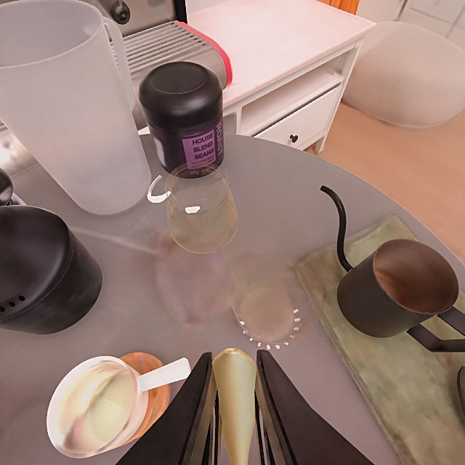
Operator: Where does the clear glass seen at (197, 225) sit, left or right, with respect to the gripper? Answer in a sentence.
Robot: The side of the gripper that the clear glass seen at (197, 225) is on is the left.
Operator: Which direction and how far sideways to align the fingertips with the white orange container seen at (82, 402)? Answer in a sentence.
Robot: I need to move sideways to line up with the white orange container, and the move is 5.0in to the left.
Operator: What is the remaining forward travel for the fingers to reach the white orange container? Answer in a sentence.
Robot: The approach depth from the fingertips to the white orange container is about 4.0in.
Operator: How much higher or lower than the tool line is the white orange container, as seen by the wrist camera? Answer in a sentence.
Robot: In the wrist view, the vertical jog that puts the tool tip in line with the white orange container is 5.4in down.
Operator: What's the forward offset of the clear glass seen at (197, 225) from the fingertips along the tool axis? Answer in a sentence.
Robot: The forward distance from the fingertips along the tool axis to the clear glass seen at (197, 225) is 8.3in.
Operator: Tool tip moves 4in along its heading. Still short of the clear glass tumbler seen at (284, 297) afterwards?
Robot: yep
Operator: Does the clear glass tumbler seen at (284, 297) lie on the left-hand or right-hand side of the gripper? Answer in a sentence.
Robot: In this image, the clear glass tumbler seen at (284, 297) sits on the gripper's right.
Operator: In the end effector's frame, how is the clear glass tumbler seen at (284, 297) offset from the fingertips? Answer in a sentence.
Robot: The gripper should go 2.6in to the right, 3.8in down and 7.8in forward.
